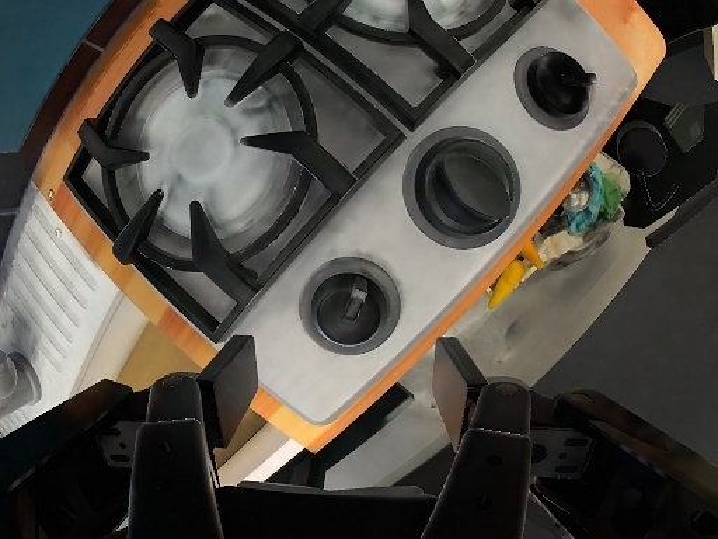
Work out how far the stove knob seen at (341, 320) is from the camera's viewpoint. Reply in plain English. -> It's about 15.3 cm away.
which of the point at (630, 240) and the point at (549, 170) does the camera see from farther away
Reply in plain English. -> The point at (630, 240) is farther.
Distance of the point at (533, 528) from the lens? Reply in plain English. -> It's about 73.9 cm away.
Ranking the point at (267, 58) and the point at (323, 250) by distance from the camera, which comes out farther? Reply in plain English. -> It would be the point at (323, 250).
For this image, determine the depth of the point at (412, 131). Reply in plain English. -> Roughly 15.3 cm.
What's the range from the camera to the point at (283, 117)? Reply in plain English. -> It's about 15.1 cm away.
